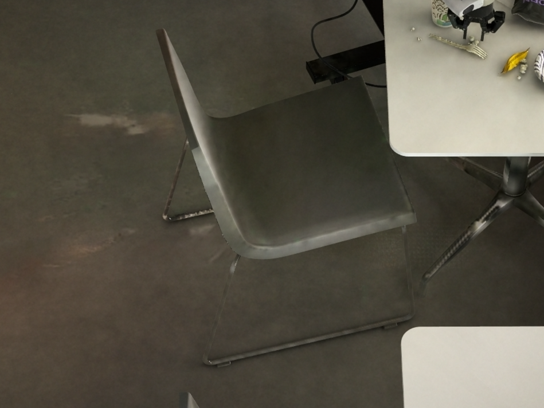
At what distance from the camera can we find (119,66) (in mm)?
5249

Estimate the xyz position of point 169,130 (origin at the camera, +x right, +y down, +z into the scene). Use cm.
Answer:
(-29.7, -21.2, 509.1)

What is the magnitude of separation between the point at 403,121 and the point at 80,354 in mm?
1111

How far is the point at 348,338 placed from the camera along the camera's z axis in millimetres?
4640

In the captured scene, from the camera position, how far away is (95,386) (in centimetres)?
455.1

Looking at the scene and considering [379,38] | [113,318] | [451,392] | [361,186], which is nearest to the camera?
[451,392]

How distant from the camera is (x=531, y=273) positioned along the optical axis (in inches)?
187.85

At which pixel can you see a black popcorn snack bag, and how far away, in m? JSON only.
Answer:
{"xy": [539, 7], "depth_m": 4.290}

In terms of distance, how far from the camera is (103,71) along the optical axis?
5.236 metres

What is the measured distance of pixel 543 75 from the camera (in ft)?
13.691

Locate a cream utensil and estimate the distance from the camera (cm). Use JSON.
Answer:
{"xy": [465, 47], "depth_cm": 426.8}

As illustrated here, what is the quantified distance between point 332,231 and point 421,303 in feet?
1.668

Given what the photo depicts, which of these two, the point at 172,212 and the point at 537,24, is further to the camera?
the point at 172,212

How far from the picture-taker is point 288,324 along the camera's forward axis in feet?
15.319

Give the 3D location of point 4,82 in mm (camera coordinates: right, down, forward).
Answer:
(-792, -359, 5210)

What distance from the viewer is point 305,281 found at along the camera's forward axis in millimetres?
4756

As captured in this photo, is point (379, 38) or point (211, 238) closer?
point (211, 238)

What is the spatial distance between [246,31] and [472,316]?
1.217 meters

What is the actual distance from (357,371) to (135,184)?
873mm

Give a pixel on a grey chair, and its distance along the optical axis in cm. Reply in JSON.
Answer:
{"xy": [325, 146], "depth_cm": 447.8}
